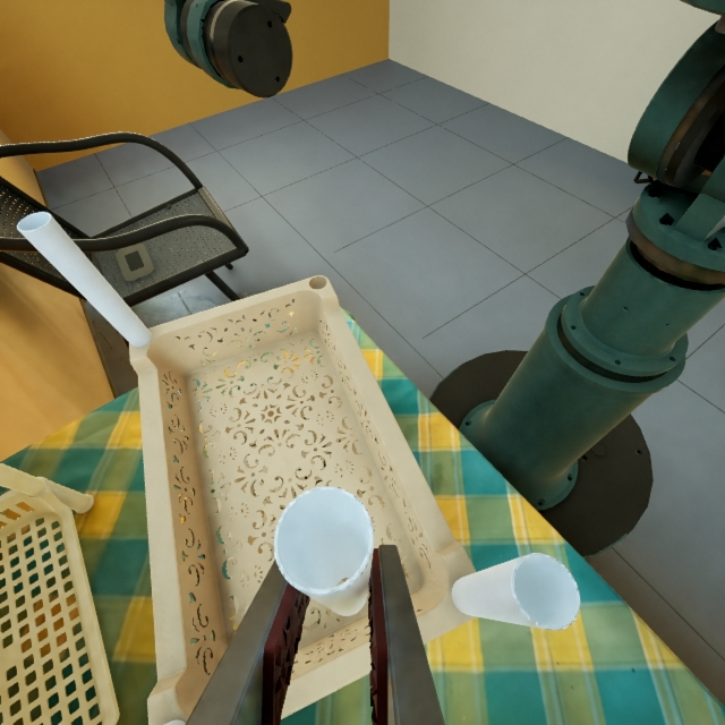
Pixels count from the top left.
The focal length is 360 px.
Who's closer to the camera, the beige basket rack at (x=402, y=484) or the white tube at (x=138, y=335)? Answer: beige basket rack
Is the point at (x=487, y=494) nearer the camera than the point at (x=493, y=271), or is it the reverse? Answer: point at (x=487, y=494)
I'm trying to figure out if the point at (x=708, y=673) or the point at (x=126, y=647) is closer to the camera. Which? Answer: point at (x=126, y=647)
Could you estimate how far the point at (x=717, y=122) is from the camera in mm? Digits only. Answer: 263
Which one is deeper in the image, the point at (x=110, y=329) or the point at (x=69, y=500)? Answer: point at (x=110, y=329)
Measure the white tube at (x=138, y=335) to the beige basket rack at (x=402, y=484), straight line. I need it in mm. Digits only. Answer: 231
